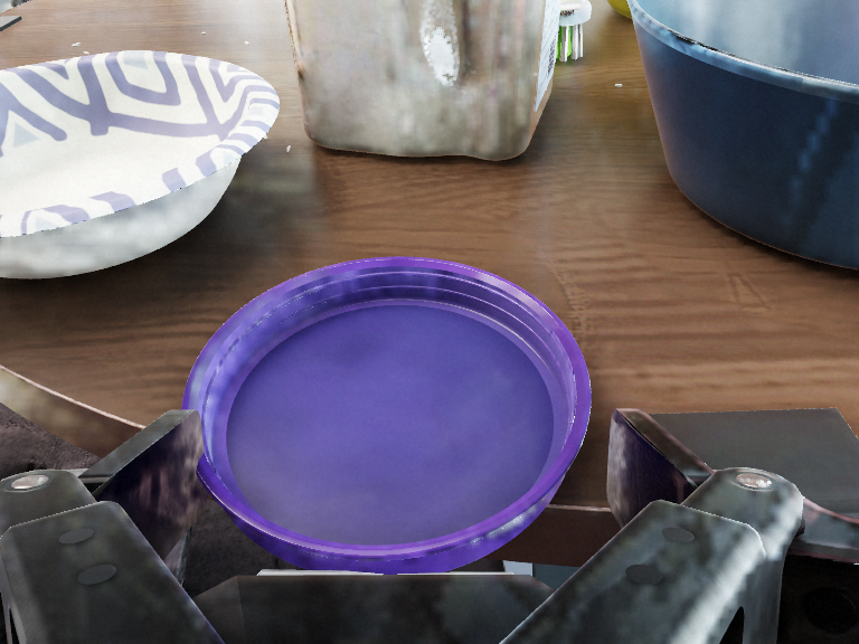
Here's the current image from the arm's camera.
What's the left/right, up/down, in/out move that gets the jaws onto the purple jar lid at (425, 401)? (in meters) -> 0.004 metres to the right, 0.003 metres up, 0.014 metres forward
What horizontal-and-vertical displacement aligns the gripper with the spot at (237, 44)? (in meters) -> 0.116 metres to the left, 0.160 metres up
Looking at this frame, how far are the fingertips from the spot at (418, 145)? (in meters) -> 0.150 metres
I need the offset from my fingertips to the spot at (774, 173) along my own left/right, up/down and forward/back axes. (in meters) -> 0.104 metres to the right, 0.062 metres up, 0.045 metres forward
